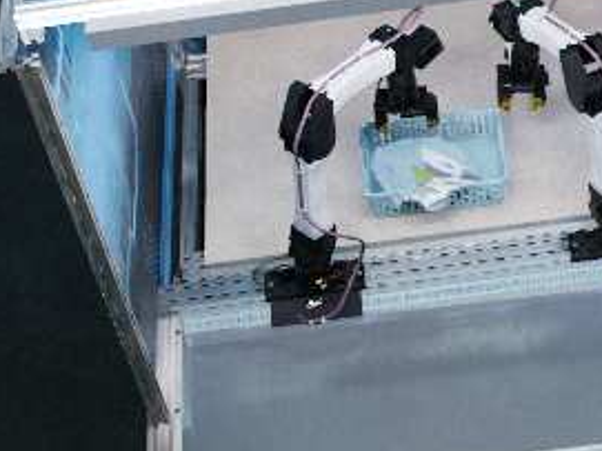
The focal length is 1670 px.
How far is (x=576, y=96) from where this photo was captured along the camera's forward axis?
304.6 cm

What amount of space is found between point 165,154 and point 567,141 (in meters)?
0.88

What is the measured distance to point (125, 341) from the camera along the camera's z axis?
2989mm

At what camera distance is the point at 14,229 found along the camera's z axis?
464.2cm

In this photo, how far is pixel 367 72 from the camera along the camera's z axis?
3100mm

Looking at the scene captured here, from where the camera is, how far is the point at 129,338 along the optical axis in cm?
300.0

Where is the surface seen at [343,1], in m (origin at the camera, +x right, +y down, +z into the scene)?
(0.061, -0.326, 2.420)

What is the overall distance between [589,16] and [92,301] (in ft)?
5.03

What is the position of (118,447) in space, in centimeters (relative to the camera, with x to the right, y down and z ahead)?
(-43.7, 53.5, 410.6)

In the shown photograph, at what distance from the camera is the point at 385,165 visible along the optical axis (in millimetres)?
3449

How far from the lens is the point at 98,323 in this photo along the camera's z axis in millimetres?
4375

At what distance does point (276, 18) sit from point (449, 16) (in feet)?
4.70

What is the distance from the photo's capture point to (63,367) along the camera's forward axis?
4296 mm

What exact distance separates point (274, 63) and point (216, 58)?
0.14m

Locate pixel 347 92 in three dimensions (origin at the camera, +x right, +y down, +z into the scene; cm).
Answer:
(8.6, -24.6, 308.1)

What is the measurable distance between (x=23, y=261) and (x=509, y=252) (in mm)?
1694

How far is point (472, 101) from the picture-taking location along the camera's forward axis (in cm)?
362.2

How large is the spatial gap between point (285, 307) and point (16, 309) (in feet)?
4.38
